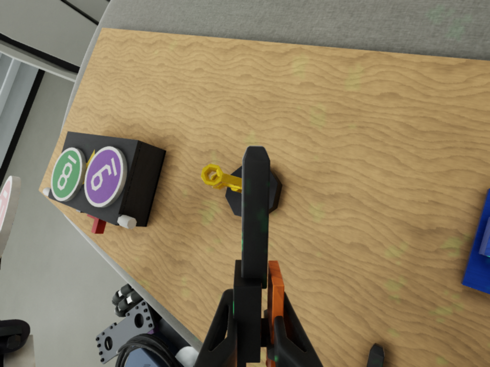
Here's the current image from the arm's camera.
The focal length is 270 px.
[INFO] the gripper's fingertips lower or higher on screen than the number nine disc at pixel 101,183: lower
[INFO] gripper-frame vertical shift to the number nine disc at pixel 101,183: down: 2.9 cm
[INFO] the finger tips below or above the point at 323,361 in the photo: above
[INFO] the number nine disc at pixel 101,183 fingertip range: 23.4 cm
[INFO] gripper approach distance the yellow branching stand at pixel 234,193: 13.7 cm
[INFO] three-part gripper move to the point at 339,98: right: 6.8 cm / up: 5.4 cm / forward: 14.5 cm
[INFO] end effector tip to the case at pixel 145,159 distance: 21.6 cm
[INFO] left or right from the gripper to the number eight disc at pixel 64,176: left
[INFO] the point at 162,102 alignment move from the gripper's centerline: left: 9.9 cm / up: 4.3 cm
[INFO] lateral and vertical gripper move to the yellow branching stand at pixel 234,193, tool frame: left: 1.3 cm / down: 2.2 cm
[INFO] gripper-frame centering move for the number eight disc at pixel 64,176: left: 20.8 cm / down: 3.5 cm
